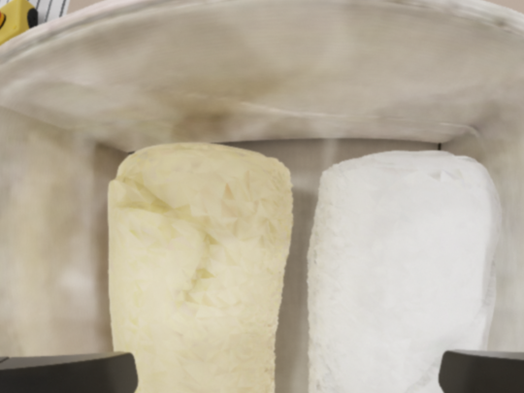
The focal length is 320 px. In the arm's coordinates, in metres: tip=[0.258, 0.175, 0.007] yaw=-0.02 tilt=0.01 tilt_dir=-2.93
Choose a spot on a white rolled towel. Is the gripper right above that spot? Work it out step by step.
White rolled towel: at (391, 242)
Spot straight below the gripper: (285, 280)
Offset right in the image ≈ 0.034 m
Offset up in the image ≈ 0.031 m
Image right, in the arm's axes = (cos(yaw), sin(yaw)) = (cos(-0.02), sin(-0.02)) = (1.000, -0.020)
Image up, in the arm's axes = (-sin(yaw), cos(yaw)) = (0.020, 1.000)
Move = offset right × image right + offset up × image up = 0.034 × (1.000, -0.020) + 0.031 × (0.020, 1.000) = (0.035, 0.030) m
New position = tip + move = (0.258, 0.175) + (0.035, 0.030) = (0.293, 0.205) m
Length of the move = √(0.035² + 0.030²) = 0.046 m
Lined up (within 0.02 m)? 0.046 ≥ 0.02, so no
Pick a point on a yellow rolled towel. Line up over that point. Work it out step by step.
Yellow rolled towel: at (209, 266)
Spot straight below the gripper: (285, 280)
Offset right in the image ≈ -0.026 m
Offset up in the image ≈ 0.023 m
Image right, in the arm's axes = (cos(yaw), sin(yaw)) = (cos(-0.02), sin(-0.02)) = (1.000, -0.020)
Image up, in the arm's axes = (-sin(yaw), cos(yaw)) = (0.020, 1.000)
Move = offset right × image right + offset up × image up = -0.026 × (1.000, -0.020) + 0.023 × (0.020, 1.000) = (-0.026, 0.024) m
New position = tip + move = (0.258, 0.175) + (-0.026, 0.024) = (0.232, 0.199) m
Length of the move = √((-0.026)² + 0.024²) = 0.035 m
Already lined up (within 0.02 m)? 0.035 ≥ 0.02, so no
